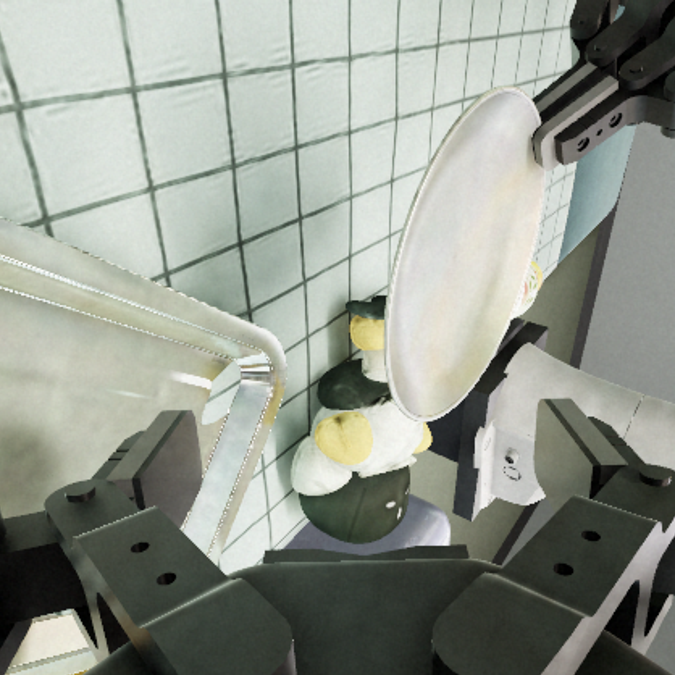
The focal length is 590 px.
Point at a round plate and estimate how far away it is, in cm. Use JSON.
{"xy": [470, 304], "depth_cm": 27.8}
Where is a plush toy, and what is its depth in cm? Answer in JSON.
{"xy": [356, 396], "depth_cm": 36.9}
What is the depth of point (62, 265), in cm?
20.4
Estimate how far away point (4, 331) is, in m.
0.210
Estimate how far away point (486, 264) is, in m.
0.277
